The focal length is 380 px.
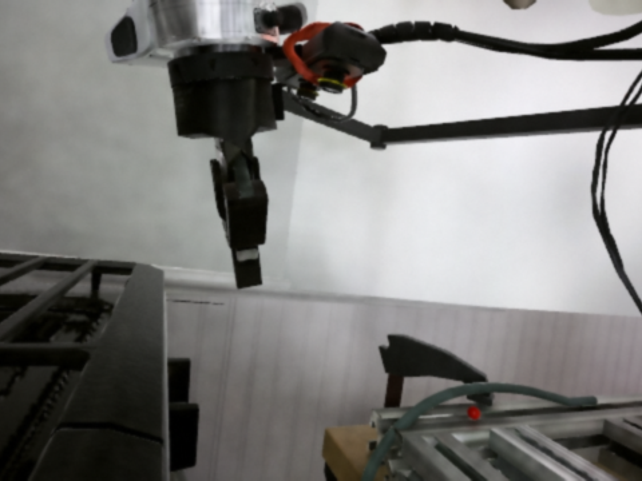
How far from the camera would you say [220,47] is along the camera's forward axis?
0.238m

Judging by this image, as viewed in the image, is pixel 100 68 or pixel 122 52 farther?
pixel 100 68

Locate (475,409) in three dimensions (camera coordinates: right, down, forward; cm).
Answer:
(11.2, 12.4, 28.7)

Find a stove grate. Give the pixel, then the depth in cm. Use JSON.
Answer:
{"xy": [133, 389], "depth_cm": 14.7}

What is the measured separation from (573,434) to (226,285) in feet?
1.434

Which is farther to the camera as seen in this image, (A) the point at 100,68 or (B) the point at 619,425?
(A) the point at 100,68

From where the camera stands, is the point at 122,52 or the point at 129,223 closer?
the point at 122,52

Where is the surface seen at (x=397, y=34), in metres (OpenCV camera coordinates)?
(0.047, -0.128, 0.239)

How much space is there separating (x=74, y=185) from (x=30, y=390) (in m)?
0.366

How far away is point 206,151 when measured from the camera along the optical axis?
1.816ft

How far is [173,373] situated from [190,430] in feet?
0.311

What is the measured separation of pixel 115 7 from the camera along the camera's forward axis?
49.4cm

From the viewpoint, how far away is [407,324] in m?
0.710

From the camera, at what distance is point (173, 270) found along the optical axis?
545 millimetres

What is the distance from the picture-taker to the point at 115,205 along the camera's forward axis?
51.2cm

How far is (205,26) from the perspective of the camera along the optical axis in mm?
223

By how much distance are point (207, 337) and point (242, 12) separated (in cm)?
46.9

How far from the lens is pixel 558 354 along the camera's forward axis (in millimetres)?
864
